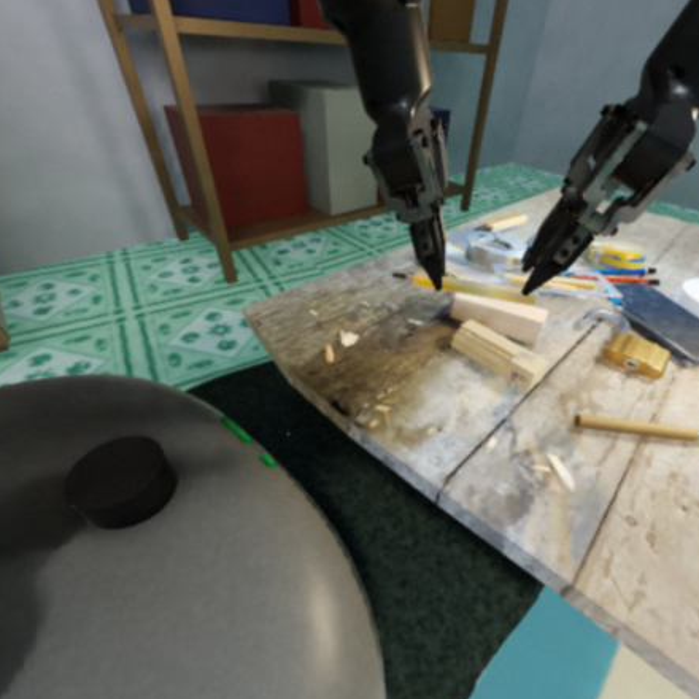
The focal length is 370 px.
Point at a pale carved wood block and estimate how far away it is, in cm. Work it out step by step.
Location: (509, 366)
Opposite edges: (458, 328), (541, 379)
Span in the image = sqrt((541 - 458)^2 + (379 - 328)^2) = 97 px
Real span ≈ 10.4 cm
Distance from the camera = focal length * real span / span in the image = 370 * 10.4 / 97 = 39.7 cm
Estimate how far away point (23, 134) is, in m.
0.949
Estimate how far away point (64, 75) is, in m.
0.944
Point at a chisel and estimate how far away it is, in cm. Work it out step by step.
Location: (505, 293)
Opposite edges: (441, 282), (536, 299)
Span in the image = sqrt((536 - 441)^2 + (299 - 282)^2) = 97 px
Real span ≈ 8.1 cm
Distance from the camera = focal length * real span / span in the image = 370 * 8.1 / 97 = 30.9 cm
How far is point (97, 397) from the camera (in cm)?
34.5
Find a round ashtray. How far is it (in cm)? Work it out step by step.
Location: (509, 247)
Opposite edges: (465, 251), (525, 251)
Span in the image = 525 - 465 = 60 px
Real span ≈ 9.0 cm
Distance from the camera = focal length * real span / span in the image = 370 * 9.0 / 60 = 55.5 cm
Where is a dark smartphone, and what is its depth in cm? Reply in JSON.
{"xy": [636, 299], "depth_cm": 50.9}
